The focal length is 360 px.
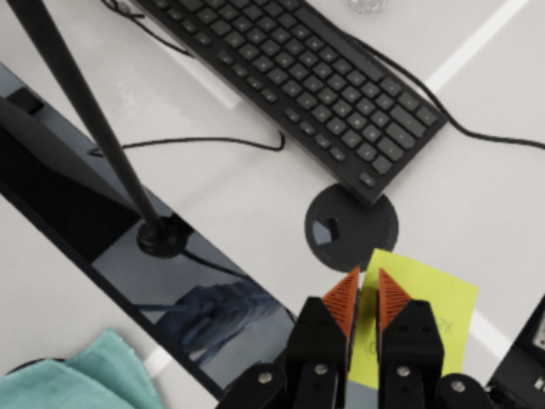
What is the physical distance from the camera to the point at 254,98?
359mm

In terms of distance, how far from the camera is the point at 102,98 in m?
0.42

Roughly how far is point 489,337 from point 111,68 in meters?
0.46

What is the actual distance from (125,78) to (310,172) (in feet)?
0.68

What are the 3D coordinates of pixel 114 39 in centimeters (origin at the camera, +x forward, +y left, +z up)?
(43.9, 14.6, 16.6)

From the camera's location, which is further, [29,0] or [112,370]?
[112,370]

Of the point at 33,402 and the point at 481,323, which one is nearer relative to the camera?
the point at 481,323

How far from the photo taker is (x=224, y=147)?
1.268 feet

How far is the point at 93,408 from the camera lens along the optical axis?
322 mm

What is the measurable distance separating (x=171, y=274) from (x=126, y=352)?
855 millimetres

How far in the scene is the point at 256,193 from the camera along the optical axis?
14.49 inches

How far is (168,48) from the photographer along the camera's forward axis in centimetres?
42.7

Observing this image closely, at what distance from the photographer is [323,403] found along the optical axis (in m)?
0.11

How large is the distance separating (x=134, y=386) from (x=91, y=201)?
2.524ft

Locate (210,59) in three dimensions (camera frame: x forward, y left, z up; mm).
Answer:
(377, 47, 134)

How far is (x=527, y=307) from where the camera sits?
291 millimetres

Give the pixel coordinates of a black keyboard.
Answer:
(261,49)

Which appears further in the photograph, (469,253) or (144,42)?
(144,42)
